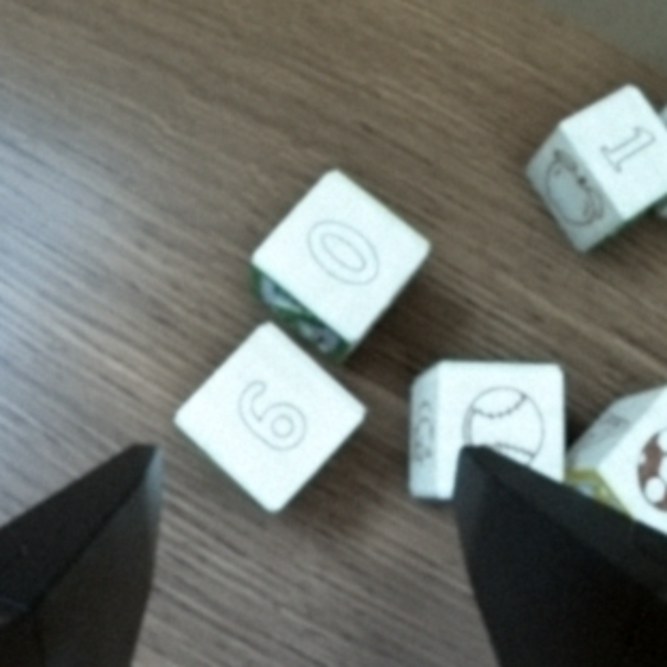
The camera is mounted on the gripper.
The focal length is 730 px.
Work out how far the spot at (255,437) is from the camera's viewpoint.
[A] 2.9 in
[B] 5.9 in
B
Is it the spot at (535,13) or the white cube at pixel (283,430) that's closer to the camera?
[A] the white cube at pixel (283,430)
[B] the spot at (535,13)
A
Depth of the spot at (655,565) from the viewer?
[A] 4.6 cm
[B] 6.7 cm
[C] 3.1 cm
B
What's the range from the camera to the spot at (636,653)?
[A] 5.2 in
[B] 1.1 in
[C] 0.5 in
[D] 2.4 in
D
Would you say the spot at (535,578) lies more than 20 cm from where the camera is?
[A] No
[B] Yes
A
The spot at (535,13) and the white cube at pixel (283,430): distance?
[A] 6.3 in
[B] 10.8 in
A
